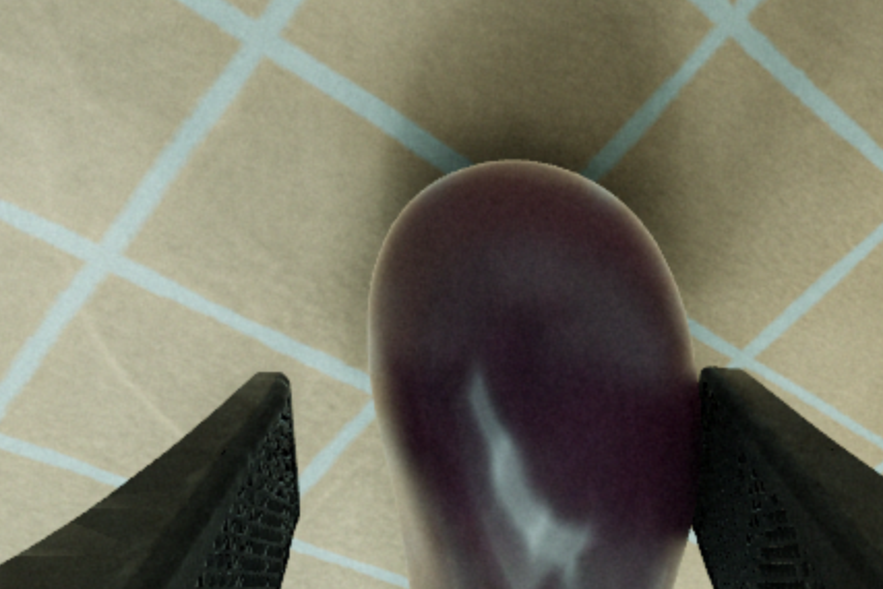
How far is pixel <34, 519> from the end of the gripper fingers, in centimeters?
~8.2 cm
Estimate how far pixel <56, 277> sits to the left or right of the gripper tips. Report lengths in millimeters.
61 mm left
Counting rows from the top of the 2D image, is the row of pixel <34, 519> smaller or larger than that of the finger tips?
larger
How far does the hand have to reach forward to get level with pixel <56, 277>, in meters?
~0.008 m
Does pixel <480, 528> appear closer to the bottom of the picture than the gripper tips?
yes
